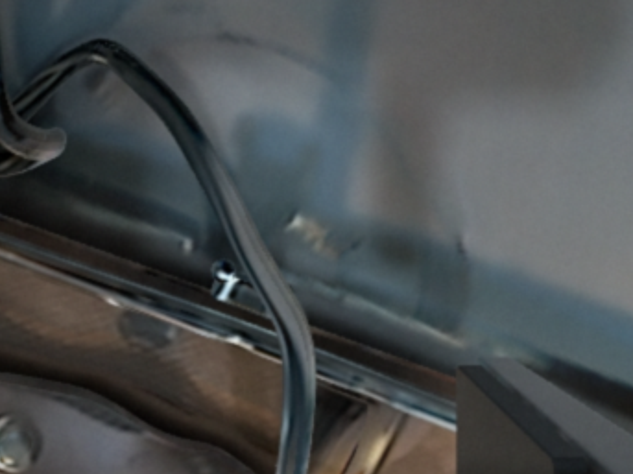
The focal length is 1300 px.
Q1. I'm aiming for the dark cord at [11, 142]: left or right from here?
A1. left

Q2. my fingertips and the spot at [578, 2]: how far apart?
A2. 3.9in

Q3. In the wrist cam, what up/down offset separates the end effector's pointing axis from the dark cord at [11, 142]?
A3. up: 1.5in

